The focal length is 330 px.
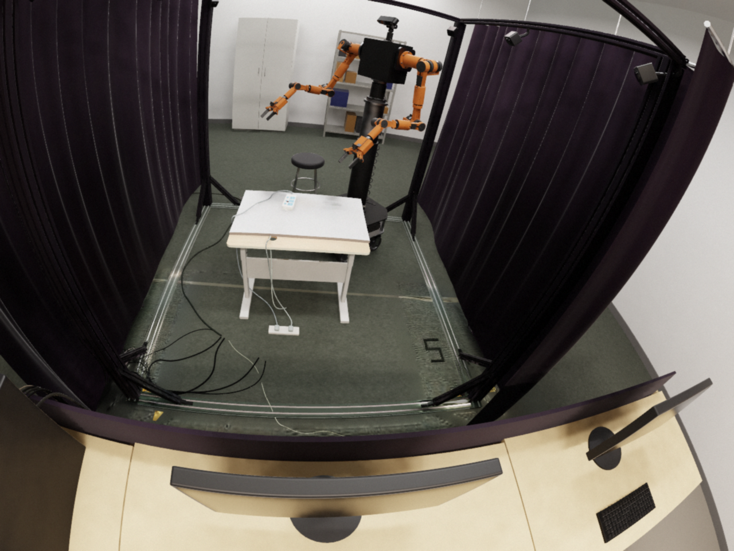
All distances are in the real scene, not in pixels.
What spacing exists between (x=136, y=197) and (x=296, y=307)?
1.37 meters

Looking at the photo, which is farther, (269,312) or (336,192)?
(336,192)

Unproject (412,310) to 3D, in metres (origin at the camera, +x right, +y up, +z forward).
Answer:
(0.341, -0.259, 2.412)

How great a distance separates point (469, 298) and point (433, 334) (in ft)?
1.28

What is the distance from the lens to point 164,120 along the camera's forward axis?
2074 millimetres

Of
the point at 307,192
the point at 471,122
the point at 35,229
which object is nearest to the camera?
the point at 35,229

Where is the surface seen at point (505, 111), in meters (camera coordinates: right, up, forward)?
(1.002, 1.185, 2.011)

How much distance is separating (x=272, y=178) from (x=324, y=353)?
2426 millimetres

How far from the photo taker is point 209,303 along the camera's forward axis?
2081 mm

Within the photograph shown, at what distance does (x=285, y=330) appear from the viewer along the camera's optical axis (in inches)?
79.85

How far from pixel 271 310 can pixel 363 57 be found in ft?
5.97

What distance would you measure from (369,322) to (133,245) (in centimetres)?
169.8

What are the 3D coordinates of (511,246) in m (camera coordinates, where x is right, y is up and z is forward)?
(0.932, 0.186, 1.955)

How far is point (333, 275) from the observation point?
6.998ft

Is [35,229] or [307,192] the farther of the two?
[307,192]

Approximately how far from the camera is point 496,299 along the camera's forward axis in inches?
81.37

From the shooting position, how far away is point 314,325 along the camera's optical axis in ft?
7.00

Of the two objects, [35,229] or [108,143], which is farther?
[108,143]

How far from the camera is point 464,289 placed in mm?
2450

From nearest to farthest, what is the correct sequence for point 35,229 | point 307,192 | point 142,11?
point 35,229 < point 142,11 < point 307,192

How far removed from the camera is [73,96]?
914mm

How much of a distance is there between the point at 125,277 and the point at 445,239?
100.40 inches

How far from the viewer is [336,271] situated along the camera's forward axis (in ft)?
6.92
